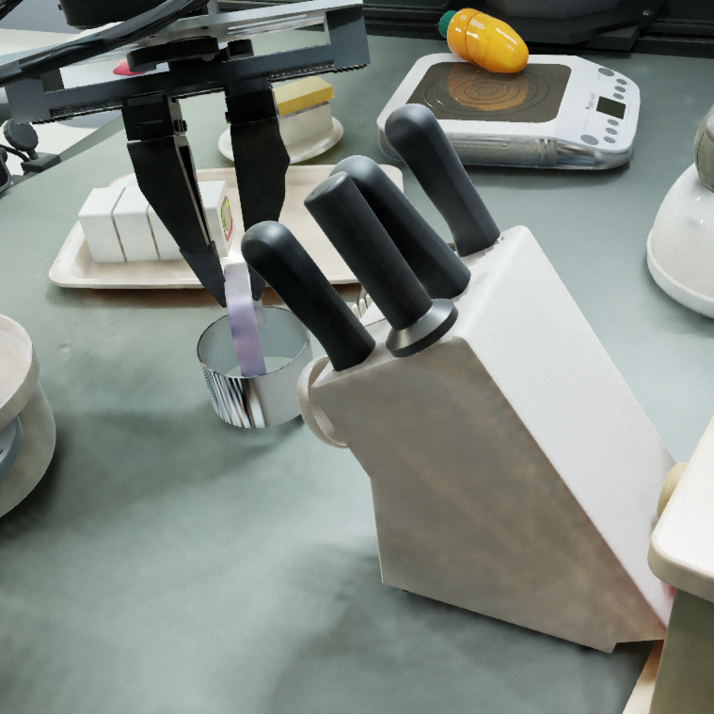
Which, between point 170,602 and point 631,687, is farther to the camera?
point 170,602

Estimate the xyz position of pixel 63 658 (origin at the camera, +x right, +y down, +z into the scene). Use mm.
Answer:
(-116, 119, 339)

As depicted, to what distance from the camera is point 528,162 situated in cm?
60.4

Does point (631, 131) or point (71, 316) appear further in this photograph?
point (631, 131)

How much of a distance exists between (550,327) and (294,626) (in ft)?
0.512

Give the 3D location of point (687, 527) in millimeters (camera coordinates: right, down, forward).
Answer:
(86, 45, 222)

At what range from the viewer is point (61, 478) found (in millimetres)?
419

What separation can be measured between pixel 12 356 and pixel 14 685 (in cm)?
17.0

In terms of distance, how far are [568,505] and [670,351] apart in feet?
0.681

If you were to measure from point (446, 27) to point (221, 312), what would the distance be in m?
0.341

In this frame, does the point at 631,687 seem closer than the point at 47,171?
Yes

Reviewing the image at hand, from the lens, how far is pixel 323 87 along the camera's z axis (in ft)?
2.220

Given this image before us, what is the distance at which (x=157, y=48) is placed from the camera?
1.138ft

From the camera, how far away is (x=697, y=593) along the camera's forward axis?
8.49 inches

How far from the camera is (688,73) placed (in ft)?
2.410

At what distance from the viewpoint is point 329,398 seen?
0.951ft

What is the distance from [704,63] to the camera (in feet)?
2.449
